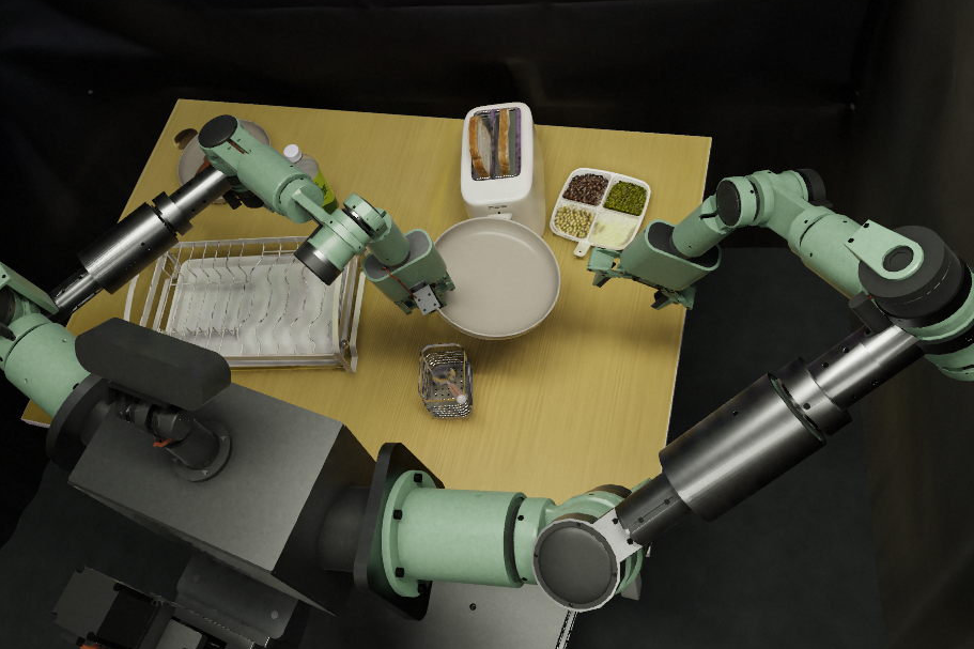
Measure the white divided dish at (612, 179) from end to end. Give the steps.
Physical span ~ 16.7 cm
Endpoints: (557, 200), (639, 228)
Span in pixels = sqrt((639 - 557)**2 + (228 - 200)**2) = 87 px
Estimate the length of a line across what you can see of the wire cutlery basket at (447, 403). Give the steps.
Physical span ~ 13.3 cm
Endpoints: (445, 343), (445, 420)
Span in pixels = 420 - 343 = 77 px
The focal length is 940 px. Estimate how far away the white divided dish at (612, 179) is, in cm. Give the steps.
Distance = focal length * physical span / span in pixels = 940 * 16.7 / 87 = 180.4 cm
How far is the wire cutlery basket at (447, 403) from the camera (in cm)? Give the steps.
Distance = focal length * physical span / span in pixels = 940 * 13.3 / 77 = 162.4 cm
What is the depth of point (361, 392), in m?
1.693
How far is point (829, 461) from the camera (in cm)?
216.1
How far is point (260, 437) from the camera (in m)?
1.005
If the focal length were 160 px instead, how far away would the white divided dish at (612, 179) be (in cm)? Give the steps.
Distance = focal length * physical span / span in pixels = 160 * 16.7 / 87 = 30.7 cm
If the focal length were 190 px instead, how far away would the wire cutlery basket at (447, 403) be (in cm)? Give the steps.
Distance = focal length * physical span / span in pixels = 190 * 13.3 / 77 = 32.8 cm
